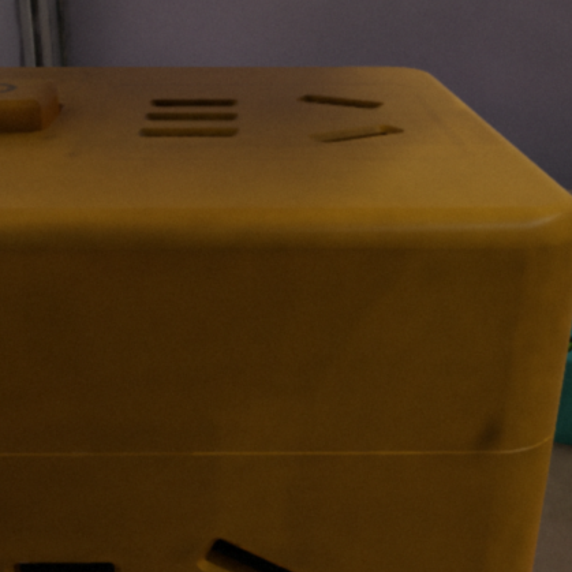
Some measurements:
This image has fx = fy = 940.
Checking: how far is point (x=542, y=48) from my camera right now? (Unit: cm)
67.3 centimeters
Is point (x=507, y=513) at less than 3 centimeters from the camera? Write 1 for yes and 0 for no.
0
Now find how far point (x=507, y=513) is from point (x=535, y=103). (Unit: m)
0.655 meters
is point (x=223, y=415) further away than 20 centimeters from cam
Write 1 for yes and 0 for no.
0
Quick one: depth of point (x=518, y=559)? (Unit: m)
0.071 meters
